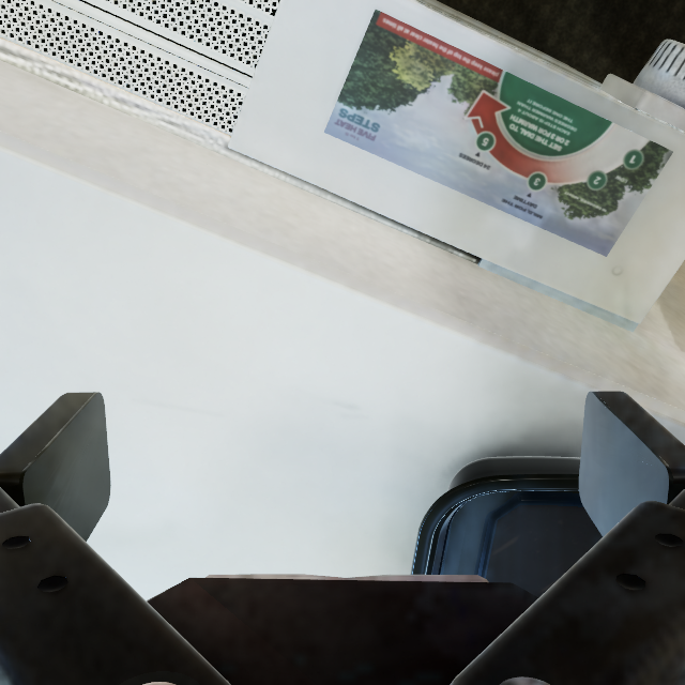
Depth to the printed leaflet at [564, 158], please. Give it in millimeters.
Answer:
About 474mm from the camera.
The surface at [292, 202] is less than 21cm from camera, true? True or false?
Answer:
false
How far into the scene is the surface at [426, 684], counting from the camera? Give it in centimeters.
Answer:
It's roughly 6.1cm from the lens.
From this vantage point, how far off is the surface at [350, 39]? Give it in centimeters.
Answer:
It's roughly 44.3cm from the lens.
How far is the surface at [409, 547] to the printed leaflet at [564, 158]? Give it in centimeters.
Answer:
That's roughly 25.6cm.
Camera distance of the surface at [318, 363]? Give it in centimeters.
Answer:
Its depth is about 35.0cm.
